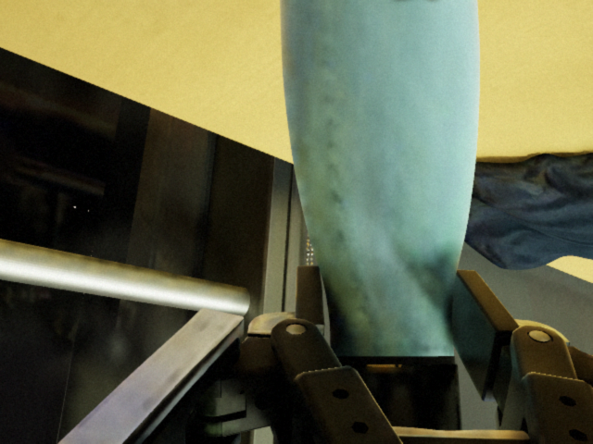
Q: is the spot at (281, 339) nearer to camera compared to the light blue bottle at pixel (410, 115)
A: yes
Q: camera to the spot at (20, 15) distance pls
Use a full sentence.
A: From the lens, the spot at (20, 15) is about 409 mm away.
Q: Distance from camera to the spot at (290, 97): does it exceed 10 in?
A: no
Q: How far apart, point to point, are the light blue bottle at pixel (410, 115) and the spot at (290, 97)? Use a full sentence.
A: Measured point to point, the light blue bottle at pixel (410, 115) and the spot at (290, 97) are 42 mm apart.
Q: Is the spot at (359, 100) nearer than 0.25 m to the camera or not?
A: yes
